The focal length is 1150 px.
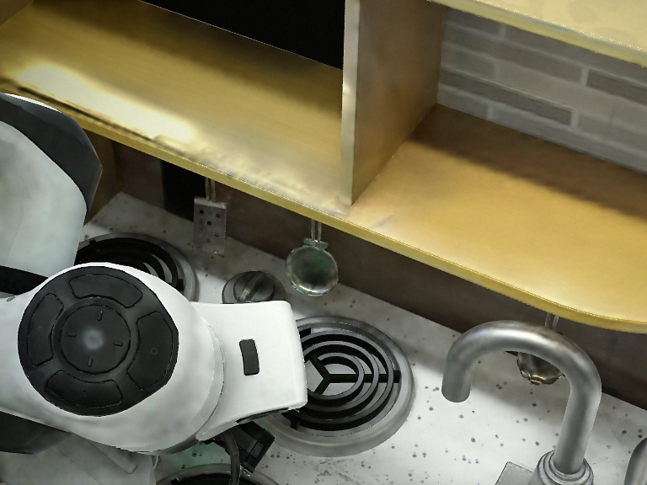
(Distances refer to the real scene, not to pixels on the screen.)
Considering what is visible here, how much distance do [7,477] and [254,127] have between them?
269mm

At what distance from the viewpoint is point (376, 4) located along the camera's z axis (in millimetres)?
625

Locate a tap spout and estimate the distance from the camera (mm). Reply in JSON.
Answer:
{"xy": [465, 356], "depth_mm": 726}

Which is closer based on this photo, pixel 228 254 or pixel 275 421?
pixel 275 421

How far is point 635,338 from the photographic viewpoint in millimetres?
862

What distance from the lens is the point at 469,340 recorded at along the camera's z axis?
72.1cm

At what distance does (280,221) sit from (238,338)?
332 mm

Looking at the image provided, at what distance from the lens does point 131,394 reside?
1.696ft

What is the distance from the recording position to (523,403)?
907 mm

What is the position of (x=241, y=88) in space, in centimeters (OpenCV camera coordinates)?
(-5.6, -10.5, 78.8)

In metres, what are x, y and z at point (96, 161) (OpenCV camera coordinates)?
(-0.121, -0.043, 0.612)

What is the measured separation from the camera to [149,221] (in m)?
1.045

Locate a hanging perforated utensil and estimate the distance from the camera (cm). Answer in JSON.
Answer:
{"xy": [218, 225], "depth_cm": 92.8}

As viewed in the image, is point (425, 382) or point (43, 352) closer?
point (43, 352)

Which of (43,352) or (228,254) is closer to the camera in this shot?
(43,352)

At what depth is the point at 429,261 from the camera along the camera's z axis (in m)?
0.681

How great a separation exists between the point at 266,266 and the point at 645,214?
39.1 cm

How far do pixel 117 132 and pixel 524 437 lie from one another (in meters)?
0.386

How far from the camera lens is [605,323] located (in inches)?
25.50
